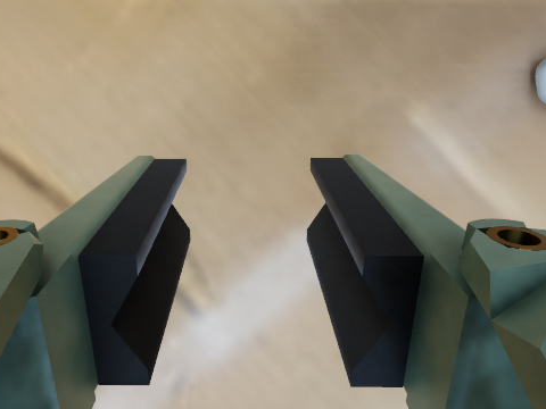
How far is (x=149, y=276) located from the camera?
74 mm

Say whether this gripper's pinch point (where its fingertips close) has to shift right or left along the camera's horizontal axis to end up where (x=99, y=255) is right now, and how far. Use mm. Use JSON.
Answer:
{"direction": "left", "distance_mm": 16}

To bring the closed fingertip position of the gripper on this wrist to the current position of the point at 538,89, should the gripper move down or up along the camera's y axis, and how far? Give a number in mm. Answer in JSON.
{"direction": "up", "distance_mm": 44}

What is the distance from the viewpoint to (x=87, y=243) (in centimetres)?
5.7

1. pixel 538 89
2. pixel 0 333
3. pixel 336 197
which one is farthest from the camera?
pixel 538 89

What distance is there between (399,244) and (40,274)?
0.045 meters

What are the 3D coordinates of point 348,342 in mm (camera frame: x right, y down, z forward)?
(11, 21, 66)

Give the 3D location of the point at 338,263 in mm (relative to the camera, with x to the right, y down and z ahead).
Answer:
(12, 11, 83)

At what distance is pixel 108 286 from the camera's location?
0.055 m

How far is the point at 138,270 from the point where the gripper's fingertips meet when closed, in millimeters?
51

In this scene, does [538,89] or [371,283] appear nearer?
[371,283]

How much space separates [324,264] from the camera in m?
0.088

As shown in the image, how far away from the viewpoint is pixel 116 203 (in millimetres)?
71

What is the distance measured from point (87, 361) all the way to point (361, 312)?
4.1 cm

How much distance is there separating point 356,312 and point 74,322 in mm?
41

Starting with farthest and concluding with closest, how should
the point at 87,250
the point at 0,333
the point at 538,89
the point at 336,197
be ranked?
the point at 538,89
the point at 336,197
the point at 87,250
the point at 0,333

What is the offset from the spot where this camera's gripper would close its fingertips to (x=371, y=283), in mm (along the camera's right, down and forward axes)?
(19, 11, -47)

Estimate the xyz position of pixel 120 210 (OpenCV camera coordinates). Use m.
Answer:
(-0.025, 0.001, 0.068)

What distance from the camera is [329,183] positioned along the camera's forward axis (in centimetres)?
8.3

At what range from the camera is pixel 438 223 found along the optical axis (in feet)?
0.209

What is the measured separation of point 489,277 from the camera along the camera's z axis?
0.134 ft

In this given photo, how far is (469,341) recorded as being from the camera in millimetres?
47

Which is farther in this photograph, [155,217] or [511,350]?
[155,217]

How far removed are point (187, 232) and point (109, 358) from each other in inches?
1.83

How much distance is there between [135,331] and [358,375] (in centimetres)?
3.3

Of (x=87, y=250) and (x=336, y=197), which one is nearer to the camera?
(x=87, y=250)
